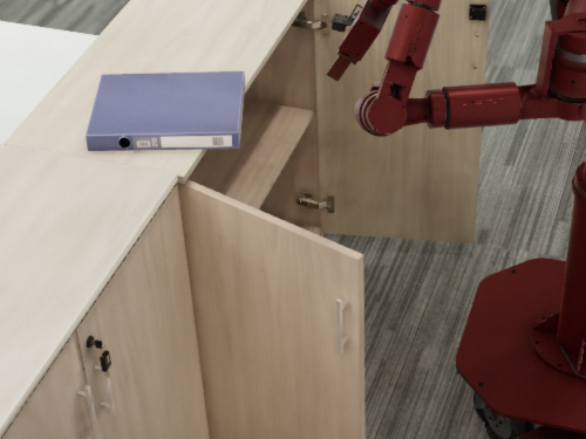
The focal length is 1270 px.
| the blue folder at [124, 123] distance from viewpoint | 262 cm |
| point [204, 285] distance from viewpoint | 270 cm |
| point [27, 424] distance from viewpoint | 210 cm |
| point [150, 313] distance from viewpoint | 253 cm |
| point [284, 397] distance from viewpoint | 274 cm |
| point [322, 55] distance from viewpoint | 330 cm |
